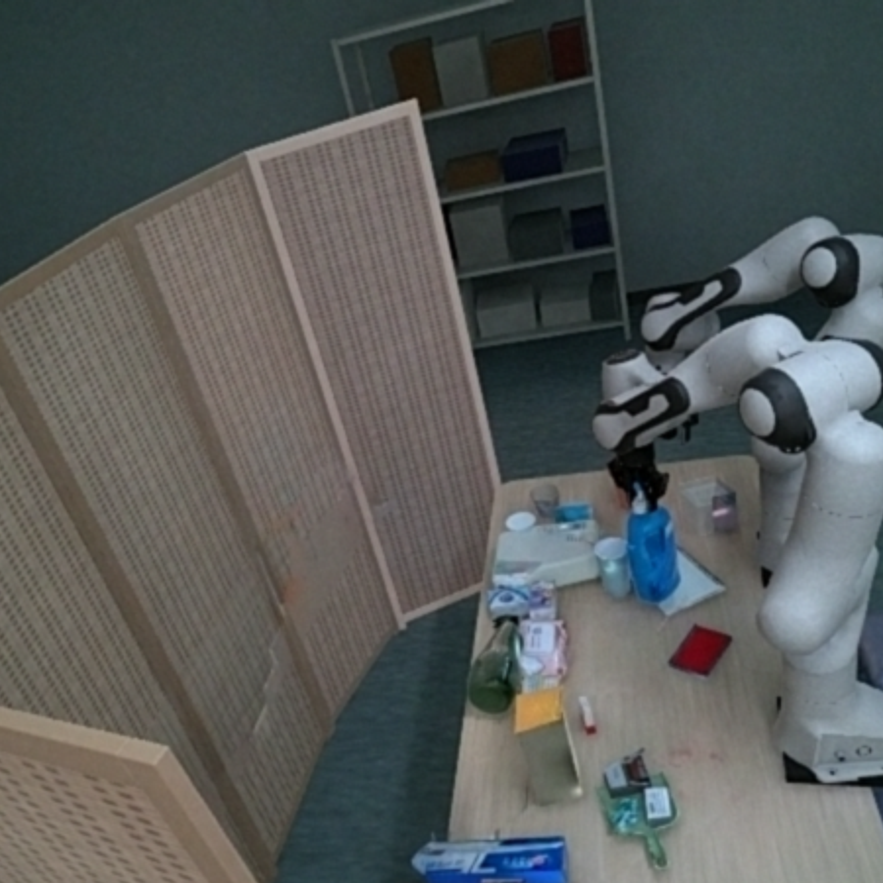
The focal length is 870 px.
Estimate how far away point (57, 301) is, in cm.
176.5
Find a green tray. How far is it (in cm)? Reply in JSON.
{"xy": [638, 827], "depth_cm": 145.3}
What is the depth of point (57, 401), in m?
1.745
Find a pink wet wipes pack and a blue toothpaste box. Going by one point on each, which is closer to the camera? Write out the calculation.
Pink wet wipes pack: at (540, 648), depth ≈ 180.7 cm
Blue toothpaste box: at (458, 858), depth ≈ 143.8 cm
Comparison: 143.8 < 180.7
Answer: blue toothpaste box
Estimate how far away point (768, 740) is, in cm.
153.7
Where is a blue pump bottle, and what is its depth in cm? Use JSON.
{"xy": [650, 585], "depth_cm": 180.5}
